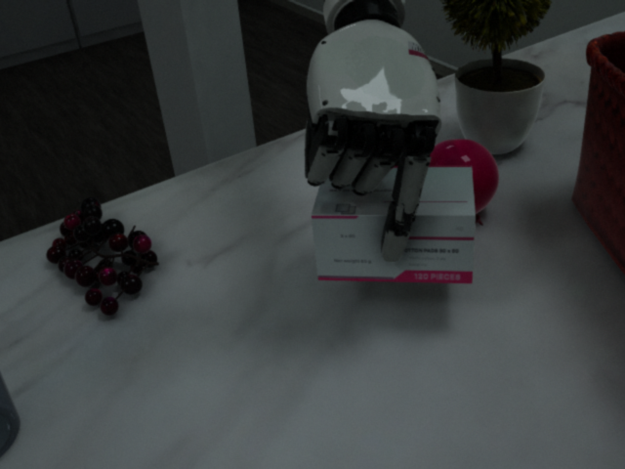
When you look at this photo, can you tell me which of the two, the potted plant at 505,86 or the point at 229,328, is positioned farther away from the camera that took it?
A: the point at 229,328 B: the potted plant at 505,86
B
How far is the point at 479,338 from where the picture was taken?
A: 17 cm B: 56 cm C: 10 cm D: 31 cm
B
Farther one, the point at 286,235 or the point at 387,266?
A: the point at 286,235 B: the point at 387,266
A
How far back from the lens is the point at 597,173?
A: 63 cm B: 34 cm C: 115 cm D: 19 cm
A
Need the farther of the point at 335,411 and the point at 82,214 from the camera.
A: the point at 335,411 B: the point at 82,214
B
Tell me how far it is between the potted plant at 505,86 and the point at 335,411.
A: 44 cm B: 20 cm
A
